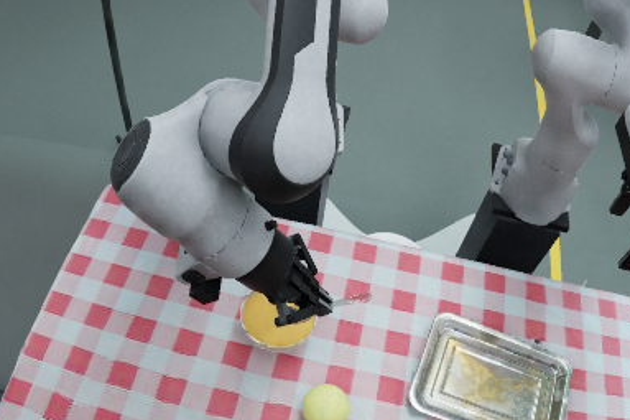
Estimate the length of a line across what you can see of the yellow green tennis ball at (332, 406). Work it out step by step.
True size ~ 6.3 cm
Edge pixels: (303, 406), (348, 406)
Size in the image = 348 - 303 = 45 px
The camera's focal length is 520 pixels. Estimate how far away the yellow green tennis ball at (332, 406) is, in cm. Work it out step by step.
Depth = focal length * true size / size in the image = 520 * 6.3 / 45 = 72.8 cm
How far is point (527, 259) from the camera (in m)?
1.10
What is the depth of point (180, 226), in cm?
45.9
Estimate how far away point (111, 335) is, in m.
0.74
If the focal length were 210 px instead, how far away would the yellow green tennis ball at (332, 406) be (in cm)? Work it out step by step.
Depth = focal length * true size / size in the image = 210 * 6.3 / 45 = 29.4 cm
